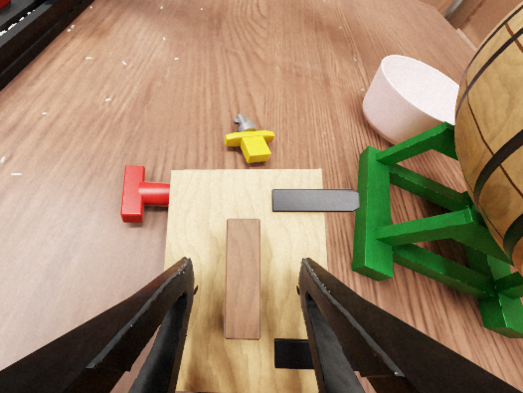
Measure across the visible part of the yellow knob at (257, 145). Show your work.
Physical size ~ 3.5 cm
Opposite edges: (234, 132), (271, 153)
Apparent size = sqrt((271 - 234)**2 + (153 - 132)**2) = 43 px
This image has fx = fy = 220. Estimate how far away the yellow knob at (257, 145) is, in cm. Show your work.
Depth = focal length * physical size / apparent size = 220 * 3.5 / 43 = 17.9 cm
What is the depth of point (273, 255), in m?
0.108
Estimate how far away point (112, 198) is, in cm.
14.5
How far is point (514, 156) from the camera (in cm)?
9.7
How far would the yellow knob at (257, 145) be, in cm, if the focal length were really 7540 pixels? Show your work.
Depth = focal length * physical size / apparent size = 7540 * 3.5 / 43 = 613.7 cm
